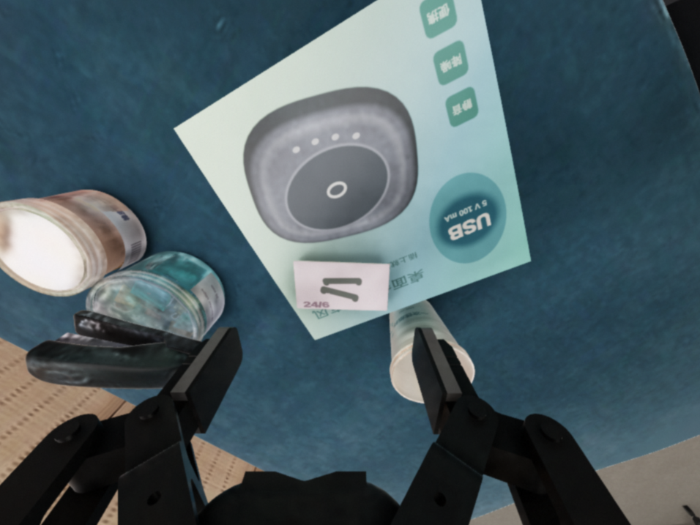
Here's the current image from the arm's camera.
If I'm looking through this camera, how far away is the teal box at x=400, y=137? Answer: About 13.5 cm
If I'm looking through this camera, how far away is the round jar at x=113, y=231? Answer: About 22.9 cm
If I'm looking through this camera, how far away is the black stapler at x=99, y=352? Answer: About 19.7 cm
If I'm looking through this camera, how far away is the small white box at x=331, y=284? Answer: About 15.4 cm
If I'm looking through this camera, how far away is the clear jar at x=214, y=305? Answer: About 26.2 cm
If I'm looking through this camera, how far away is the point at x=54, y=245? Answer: About 20.2 cm
